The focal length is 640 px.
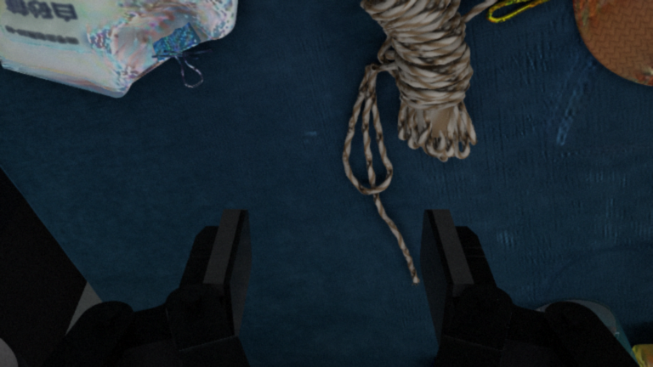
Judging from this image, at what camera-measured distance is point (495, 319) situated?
14.3 centimetres

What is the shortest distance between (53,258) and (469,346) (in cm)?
65.1

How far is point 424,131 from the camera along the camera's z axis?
0.39 metres

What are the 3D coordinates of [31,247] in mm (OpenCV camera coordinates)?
(-303, 66, 658)

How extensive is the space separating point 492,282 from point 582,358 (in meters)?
0.03

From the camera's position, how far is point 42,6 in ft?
1.14

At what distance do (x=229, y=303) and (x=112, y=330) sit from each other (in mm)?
30

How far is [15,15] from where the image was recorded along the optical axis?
0.35m

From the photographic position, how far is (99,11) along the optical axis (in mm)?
348

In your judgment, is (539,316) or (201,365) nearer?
(201,365)

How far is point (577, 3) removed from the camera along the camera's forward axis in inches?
14.47

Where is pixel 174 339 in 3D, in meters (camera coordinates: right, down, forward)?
(-0.033, 0.034, 0.138)

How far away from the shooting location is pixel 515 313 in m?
0.15

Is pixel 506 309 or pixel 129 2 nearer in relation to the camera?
pixel 506 309

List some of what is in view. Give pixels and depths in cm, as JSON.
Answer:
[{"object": "blue binder clip", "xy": [185, 38], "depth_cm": 37.0}, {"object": "beige rope", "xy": [366, 137], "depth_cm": 43.4}]

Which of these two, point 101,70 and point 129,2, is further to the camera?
point 101,70

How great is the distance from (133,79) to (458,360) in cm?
31.2

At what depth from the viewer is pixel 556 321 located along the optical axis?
14.3 cm
